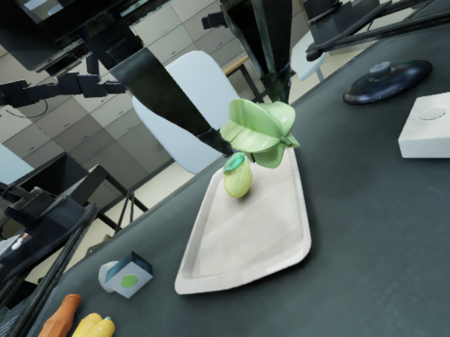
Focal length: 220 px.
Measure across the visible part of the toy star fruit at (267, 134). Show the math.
Actual span ≈ 4.7 cm
Edge pixels: (260, 165), (275, 101)
Apparent span = √((275 − 260)² + (165 − 101)²) = 66 px
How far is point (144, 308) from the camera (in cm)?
23.6
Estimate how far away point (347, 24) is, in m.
0.623
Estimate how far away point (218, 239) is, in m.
0.255
